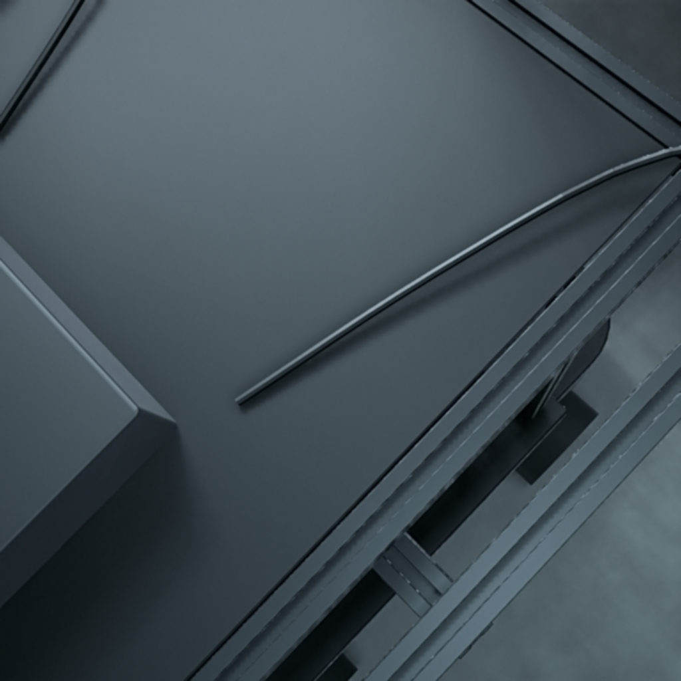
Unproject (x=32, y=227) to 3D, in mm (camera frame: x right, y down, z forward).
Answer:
(-227, -84, 604)

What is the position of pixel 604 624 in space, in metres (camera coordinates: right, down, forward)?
(0.375, 0.402, 1.163)

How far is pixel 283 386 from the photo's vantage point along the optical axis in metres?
0.549

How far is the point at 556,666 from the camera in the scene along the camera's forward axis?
1.159m

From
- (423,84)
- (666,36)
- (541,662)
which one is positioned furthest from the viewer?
(666,36)

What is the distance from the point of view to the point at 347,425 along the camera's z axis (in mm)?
536

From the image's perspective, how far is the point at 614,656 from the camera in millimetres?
1151

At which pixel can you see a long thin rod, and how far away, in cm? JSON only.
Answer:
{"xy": [260, 388], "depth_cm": 54.3}

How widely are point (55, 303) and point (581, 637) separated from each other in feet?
3.037

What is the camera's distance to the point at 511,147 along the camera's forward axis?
565 millimetres

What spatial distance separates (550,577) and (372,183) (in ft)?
2.668

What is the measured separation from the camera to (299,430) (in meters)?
0.540

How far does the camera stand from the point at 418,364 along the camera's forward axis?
539 millimetres

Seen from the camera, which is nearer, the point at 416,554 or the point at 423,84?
the point at 416,554

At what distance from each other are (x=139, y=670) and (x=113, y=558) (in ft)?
0.237

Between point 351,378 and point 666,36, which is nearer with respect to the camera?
point 351,378

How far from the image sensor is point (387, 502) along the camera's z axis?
502mm

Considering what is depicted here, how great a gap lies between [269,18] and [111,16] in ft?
0.415
